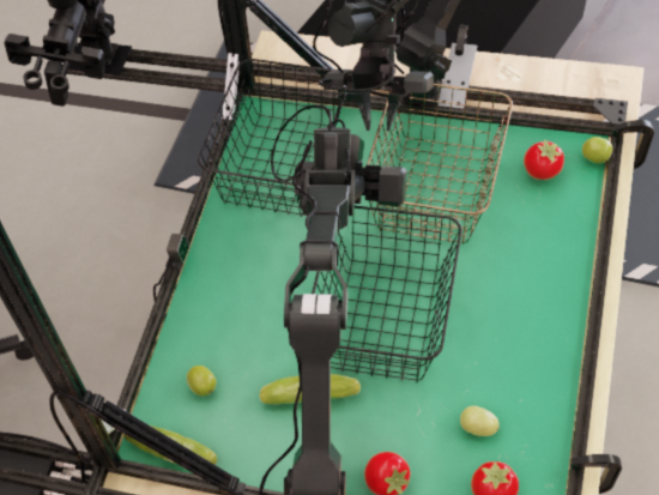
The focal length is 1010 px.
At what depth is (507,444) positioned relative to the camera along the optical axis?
5.300 ft

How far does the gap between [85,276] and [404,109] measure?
1.152 m

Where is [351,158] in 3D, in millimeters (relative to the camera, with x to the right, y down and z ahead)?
(34, -140, 1666)

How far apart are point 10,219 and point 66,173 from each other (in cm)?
22.5

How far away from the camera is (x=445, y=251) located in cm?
184.9

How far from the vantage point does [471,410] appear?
1.609 metres

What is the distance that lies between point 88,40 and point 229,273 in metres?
0.625

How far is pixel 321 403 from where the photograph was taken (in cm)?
138.9

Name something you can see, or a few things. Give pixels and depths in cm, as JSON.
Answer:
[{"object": "copper-coloured wire basket", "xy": [489, 173], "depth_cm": 186.4}]

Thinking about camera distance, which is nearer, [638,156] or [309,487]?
[309,487]

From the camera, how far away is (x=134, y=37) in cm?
335.2

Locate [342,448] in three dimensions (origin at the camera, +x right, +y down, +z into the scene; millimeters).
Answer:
(21, 327, 1620)

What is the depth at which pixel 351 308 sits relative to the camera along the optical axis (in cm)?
178.3

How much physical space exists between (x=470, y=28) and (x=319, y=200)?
4.422 feet

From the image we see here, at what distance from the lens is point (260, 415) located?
65.44 inches

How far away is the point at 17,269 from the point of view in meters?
1.171
